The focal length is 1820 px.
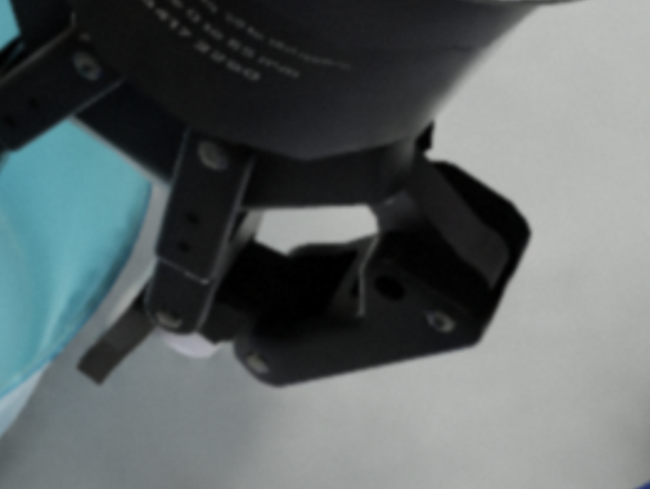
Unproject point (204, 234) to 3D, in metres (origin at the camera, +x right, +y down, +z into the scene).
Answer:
(-0.021, -0.002, 0.317)

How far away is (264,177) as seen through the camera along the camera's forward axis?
0.309 m

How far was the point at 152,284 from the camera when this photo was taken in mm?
343

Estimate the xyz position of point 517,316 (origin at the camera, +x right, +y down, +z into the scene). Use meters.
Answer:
(0.049, 0.018, 0.471)

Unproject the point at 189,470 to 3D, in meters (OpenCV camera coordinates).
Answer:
(-0.032, 0.053, 0.433)

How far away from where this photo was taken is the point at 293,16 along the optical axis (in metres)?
0.241

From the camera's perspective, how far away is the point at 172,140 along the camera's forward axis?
313 mm

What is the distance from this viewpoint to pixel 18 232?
46.5cm

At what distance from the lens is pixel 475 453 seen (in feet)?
1.455

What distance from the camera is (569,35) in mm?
538

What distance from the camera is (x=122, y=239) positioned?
391 mm

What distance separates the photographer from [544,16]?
1.779 feet
